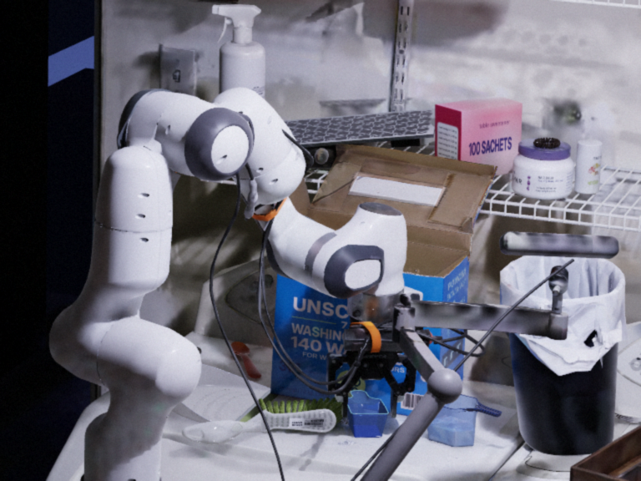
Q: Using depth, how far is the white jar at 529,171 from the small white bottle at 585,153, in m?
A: ~0.11 meters
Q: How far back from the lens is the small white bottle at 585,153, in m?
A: ~4.29 meters
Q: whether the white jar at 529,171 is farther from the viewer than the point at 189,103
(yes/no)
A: yes
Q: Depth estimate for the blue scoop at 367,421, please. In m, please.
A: ~4.03 meters
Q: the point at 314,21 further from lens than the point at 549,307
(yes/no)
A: yes
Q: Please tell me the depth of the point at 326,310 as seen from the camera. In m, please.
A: ~4.14 meters
